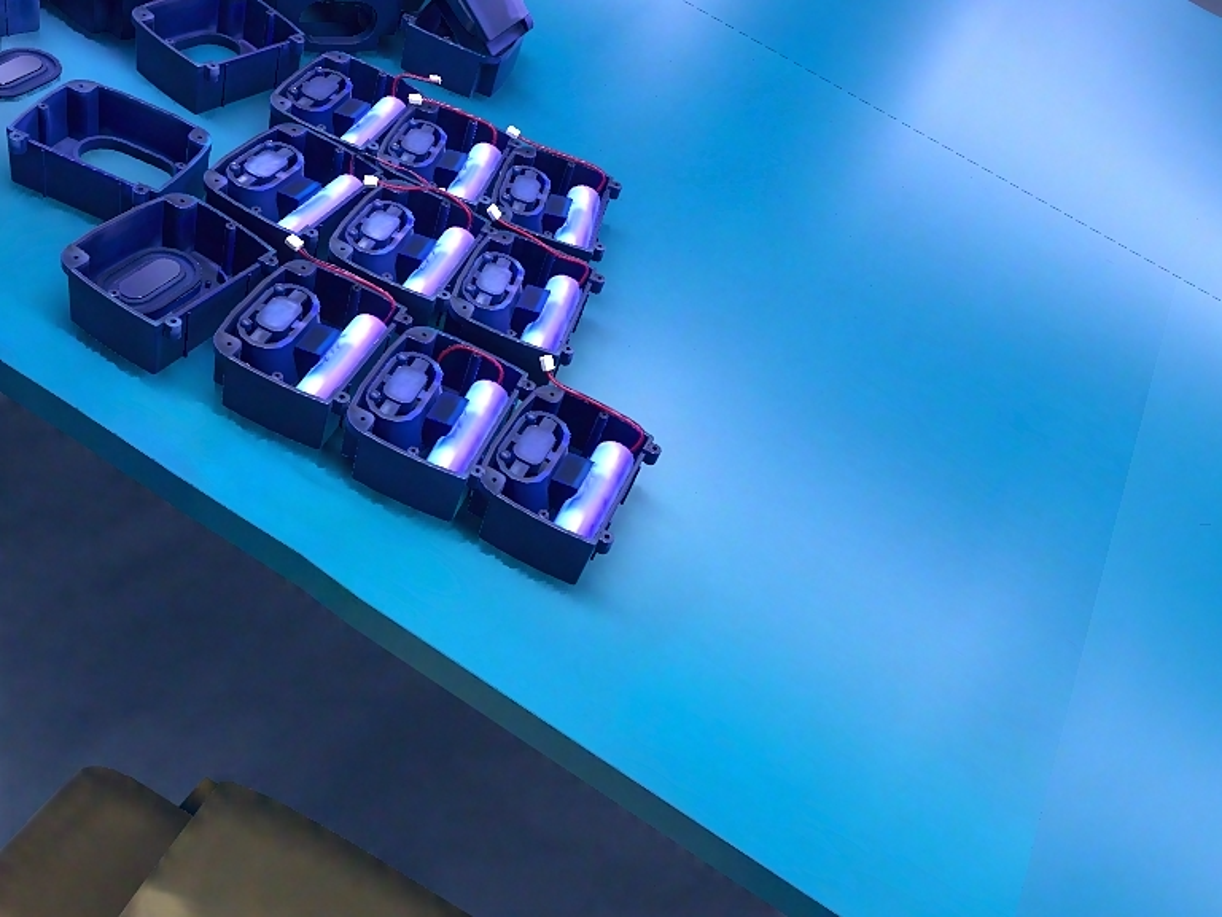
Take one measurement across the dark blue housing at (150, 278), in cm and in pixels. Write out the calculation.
Real size: about 8.3 cm
Opposite edges: (94, 338), (217, 210)
Apparent size = sqrt((217 - 94)^2 + (338 - 210)^2) = 178 px
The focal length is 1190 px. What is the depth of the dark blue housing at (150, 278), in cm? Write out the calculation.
Distance from the camera = focal length * real size / apparent size = 1190 * 8.3 / 178 = 55.5 cm
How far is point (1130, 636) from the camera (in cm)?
58.7
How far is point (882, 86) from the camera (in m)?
0.91
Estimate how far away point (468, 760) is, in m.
1.26
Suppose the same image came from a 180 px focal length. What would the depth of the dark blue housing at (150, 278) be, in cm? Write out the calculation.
Distance from the camera = focal length * real size / apparent size = 180 * 8.3 / 178 = 8.4 cm
